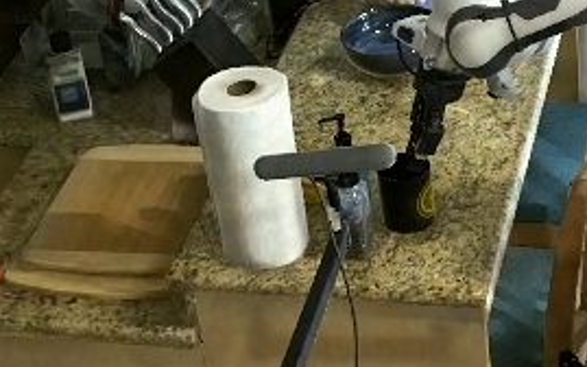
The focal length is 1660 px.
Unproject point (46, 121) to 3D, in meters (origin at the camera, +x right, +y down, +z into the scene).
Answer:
(-0.487, -0.123, 3.256)

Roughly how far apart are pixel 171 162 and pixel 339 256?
1007 mm

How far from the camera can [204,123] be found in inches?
96.21

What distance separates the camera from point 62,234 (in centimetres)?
284.4

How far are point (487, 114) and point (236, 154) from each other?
1.923 feet

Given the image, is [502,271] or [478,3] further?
[502,271]

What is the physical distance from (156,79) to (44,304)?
74.7cm

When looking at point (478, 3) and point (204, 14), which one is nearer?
point (478, 3)

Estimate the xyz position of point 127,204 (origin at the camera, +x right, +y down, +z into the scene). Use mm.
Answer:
(-291, 36, 2900)

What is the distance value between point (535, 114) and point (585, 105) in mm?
691

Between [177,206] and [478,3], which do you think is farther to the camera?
[177,206]

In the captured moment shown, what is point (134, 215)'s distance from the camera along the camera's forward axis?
2.87 m

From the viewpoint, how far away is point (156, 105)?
10.666 feet

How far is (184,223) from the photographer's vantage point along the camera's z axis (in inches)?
111.23

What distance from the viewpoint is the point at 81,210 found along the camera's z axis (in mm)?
2901

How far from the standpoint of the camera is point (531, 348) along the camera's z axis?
285.2cm

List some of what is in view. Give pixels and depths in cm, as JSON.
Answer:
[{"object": "cutting board", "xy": [77, 287], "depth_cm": 273.5}, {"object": "white paper towel roll", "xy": [243, 204], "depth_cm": 248.2}]

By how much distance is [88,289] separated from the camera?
2726 mm
